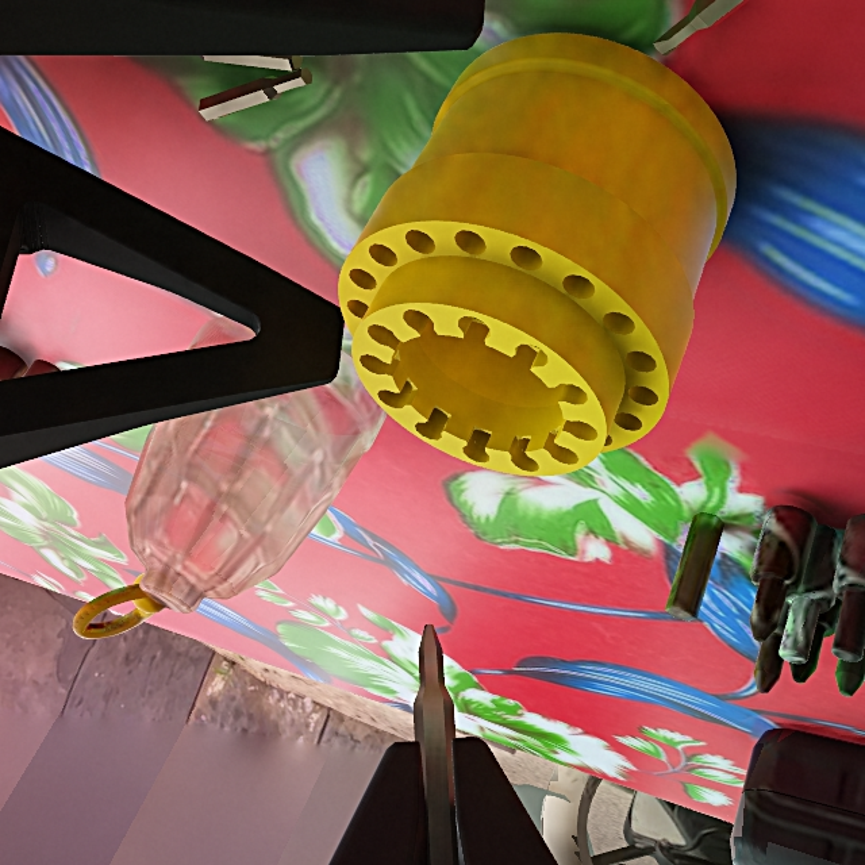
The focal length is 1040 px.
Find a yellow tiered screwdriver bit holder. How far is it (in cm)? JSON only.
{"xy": [527, 188], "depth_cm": 13.2}
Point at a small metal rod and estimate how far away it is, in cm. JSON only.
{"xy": [668, 43], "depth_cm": 14.2}
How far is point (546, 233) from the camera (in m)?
0.13
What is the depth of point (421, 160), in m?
0.15
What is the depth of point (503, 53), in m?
0.15
